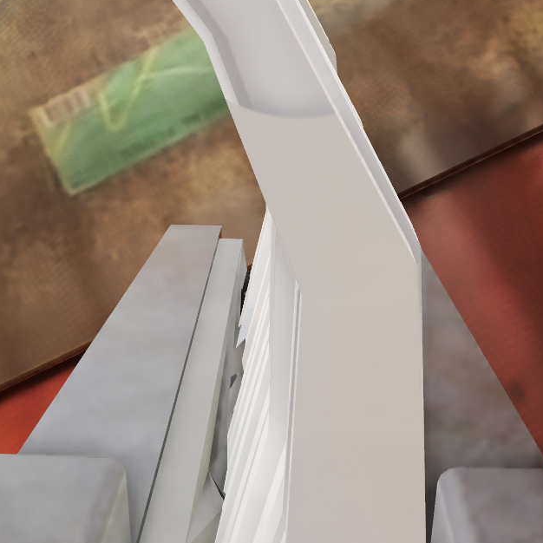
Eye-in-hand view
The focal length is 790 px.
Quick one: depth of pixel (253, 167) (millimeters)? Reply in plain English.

The camera sees pixel (253, 167) at a depth of 18 millimeters.

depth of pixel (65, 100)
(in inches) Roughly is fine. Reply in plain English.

The depth of pixel (65, 100) is 11 inches.

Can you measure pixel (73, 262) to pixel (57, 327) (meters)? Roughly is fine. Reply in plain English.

As the crow flies, pixel (73, 262) to pixel (57, 327) is 0.02 meters.

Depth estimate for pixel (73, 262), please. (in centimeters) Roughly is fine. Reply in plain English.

Measured from the camera, pixel (73, 262) is 25 centimeters away.

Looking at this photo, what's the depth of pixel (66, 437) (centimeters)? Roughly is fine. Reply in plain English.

Looking through the camera, pixel (66, 437) is about 4 centimeters away.

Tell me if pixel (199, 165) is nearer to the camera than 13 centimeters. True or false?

false

